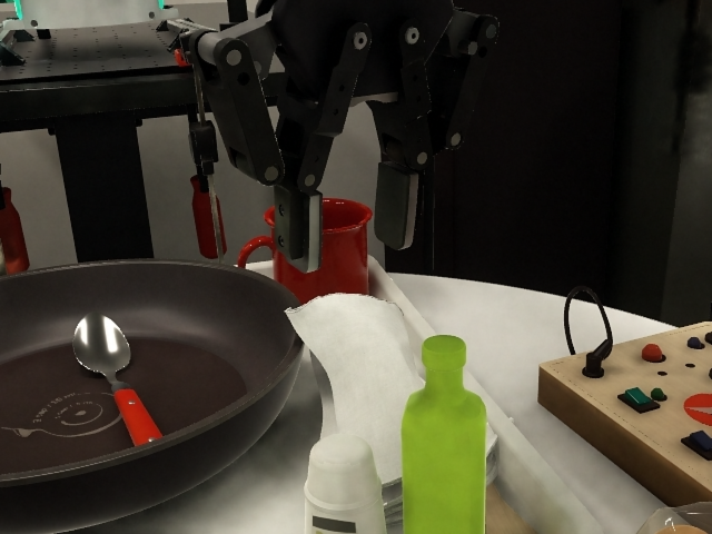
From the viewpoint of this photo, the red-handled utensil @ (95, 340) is 0.638 metres away.
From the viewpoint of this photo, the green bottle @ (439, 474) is 0.390 metres away.
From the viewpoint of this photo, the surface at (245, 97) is 0.307 metres away.
